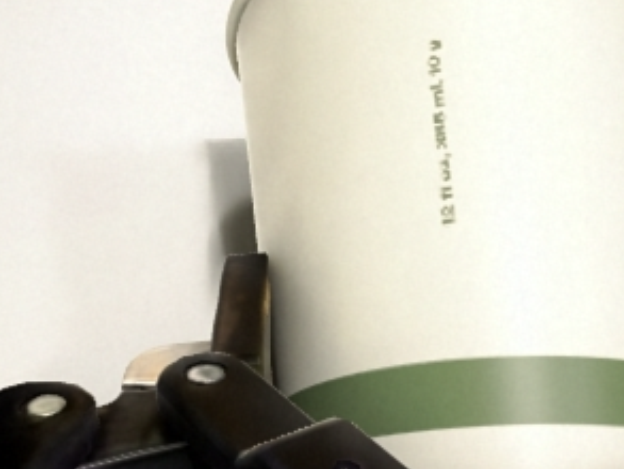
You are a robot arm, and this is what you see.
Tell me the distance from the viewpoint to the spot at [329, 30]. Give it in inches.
About 6.0 in.
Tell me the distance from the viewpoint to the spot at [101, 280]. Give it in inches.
About 8.5 in.
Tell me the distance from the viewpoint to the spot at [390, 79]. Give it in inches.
About 5.7 in.
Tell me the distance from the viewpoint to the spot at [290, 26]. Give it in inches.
About 6.3 in.
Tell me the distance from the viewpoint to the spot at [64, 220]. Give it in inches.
About 8.8 in.
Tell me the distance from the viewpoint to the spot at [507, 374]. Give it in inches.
About 5.1 in.
